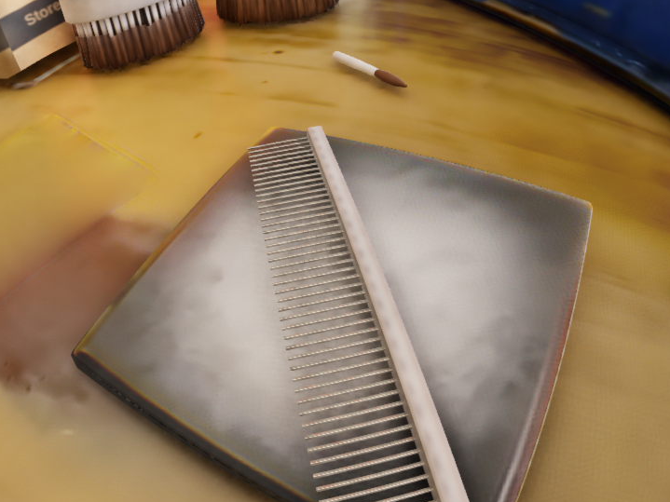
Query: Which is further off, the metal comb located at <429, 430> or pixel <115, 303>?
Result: Pixel <115, 303> is further.
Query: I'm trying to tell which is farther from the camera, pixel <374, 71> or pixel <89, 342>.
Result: Pixel <374, 71> is farther.
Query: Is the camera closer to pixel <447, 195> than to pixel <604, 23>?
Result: yes
